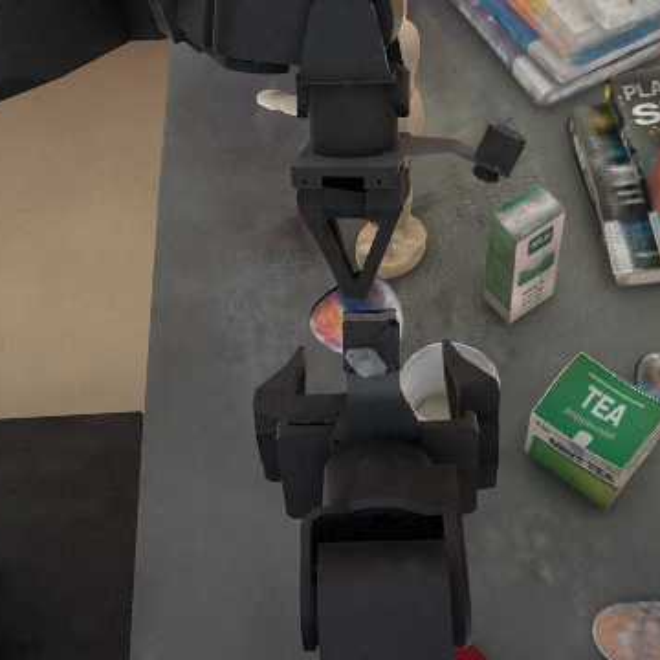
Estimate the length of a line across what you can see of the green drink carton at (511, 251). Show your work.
True span: about 6.6 cm
Edges: (485, 248), (557, 258)
Apparent span = sqrt((557 - 485)^2 + (258 - 248)^2) = 73 px
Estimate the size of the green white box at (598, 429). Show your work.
True span: about 8.8 cm
Edges: (546, 392), (641, 461)
Apparent span = sqrt((641 - 546)^2 + (461 - 392)^2) = 117 px
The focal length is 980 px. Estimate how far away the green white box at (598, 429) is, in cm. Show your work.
Depth = focal length * true span / apparent span = 980 * 8.8 / 117 = 73.7 cm
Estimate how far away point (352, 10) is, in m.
0.560
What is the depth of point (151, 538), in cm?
83.3
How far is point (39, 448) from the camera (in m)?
1.482
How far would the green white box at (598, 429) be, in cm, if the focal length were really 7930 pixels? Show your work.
Depth = focal length * true span / apparent span = 7930 * 8.8 / 117 = 596.4 cm
